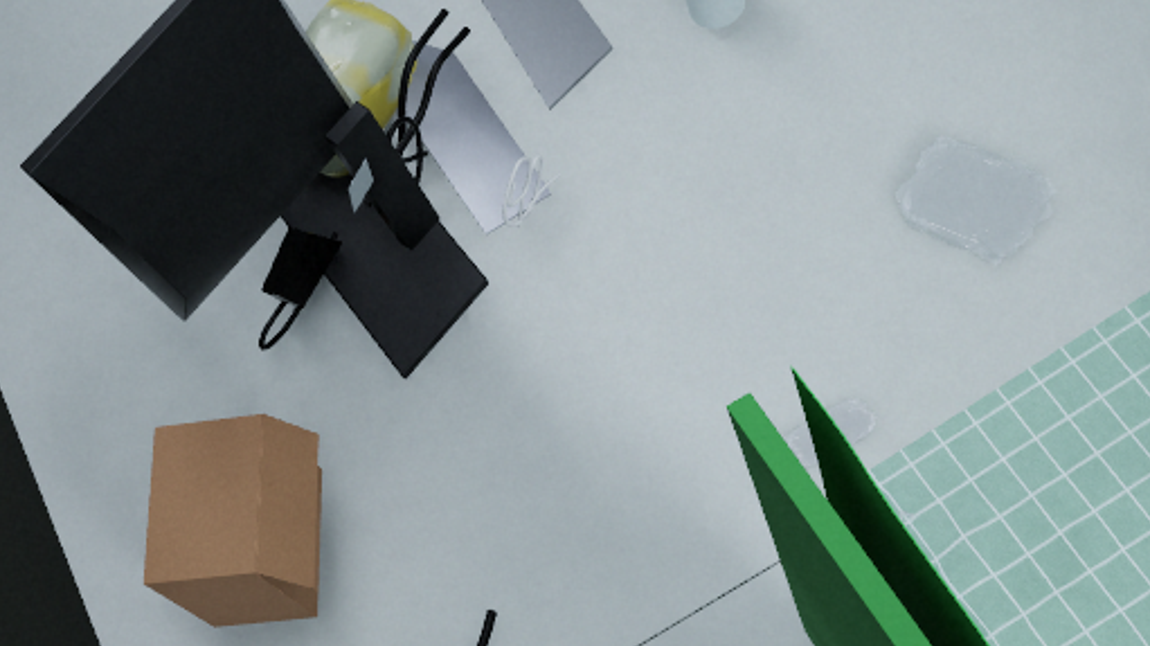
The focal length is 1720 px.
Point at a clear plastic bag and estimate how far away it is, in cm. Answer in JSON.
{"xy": [1007, 208], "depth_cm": 180.7}
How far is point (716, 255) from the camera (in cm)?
189.6
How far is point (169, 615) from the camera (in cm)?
189.1
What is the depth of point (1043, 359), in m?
1.759
